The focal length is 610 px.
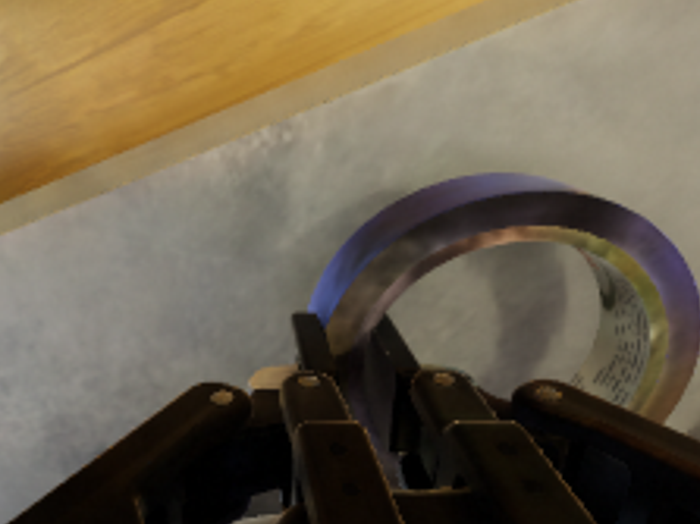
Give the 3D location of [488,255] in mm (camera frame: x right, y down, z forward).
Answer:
(38, 0, 211)

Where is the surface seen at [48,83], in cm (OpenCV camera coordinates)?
(-45.6, -25.9, 83.4)

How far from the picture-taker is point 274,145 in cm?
18.5

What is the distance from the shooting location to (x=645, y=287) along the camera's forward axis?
0.168 meters

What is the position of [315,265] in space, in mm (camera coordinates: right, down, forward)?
(-17, 2, 201)

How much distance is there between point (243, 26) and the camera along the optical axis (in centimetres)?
86.9

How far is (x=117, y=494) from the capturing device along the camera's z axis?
0.083 m

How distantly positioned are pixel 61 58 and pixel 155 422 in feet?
2.902

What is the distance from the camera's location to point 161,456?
93 mm

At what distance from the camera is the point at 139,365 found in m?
0.202

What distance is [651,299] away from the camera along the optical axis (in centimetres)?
17.0

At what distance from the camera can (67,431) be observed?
206mm

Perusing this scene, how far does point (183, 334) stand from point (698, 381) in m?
0.182

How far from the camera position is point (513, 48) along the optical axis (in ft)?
0.623
